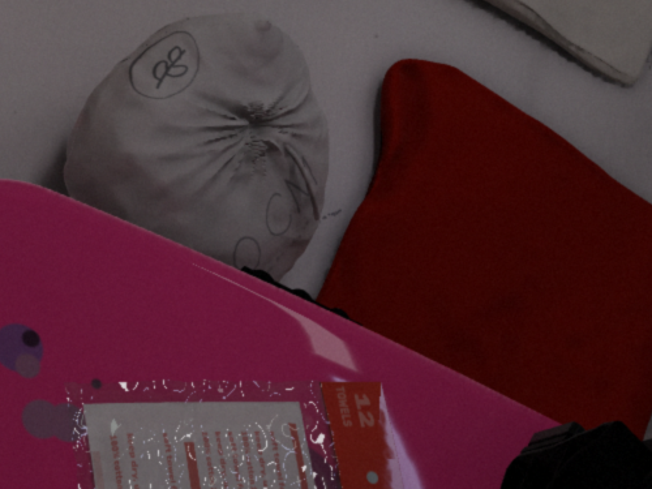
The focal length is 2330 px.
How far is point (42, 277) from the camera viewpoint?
3.189 ft

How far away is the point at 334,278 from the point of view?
1.295 m

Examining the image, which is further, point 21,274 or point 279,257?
point 279,257

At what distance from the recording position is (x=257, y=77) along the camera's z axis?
1.205 metres

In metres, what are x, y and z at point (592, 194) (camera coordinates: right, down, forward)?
(0.161, -0.030, 1.408)

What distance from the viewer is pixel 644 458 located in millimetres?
829

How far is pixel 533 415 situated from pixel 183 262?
181mm

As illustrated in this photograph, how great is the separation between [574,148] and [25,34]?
1.135ft

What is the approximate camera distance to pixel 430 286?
4.349ft

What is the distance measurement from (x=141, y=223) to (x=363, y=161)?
0.708ft

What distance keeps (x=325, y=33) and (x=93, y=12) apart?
0.148m

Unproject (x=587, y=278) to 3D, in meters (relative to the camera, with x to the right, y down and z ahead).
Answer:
(0.155, 0.020, 1.384)

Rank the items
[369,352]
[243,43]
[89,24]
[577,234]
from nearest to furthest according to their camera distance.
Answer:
1. [369,352]
2. [243,43]
3. [89,24]
4. [577,234]

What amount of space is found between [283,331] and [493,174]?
1.271 feet

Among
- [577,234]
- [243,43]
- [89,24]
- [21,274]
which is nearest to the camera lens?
[21,274]

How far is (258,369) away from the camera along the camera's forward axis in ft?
3.283

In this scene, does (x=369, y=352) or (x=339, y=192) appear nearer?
(x=369, y=352)

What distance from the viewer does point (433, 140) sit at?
1362mm

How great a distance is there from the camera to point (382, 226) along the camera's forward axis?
132.2cm

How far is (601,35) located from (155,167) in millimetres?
401

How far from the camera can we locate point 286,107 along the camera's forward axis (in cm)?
121.5

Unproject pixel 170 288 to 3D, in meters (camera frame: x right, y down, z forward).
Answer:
(-0.067, 0.019, 0.999)
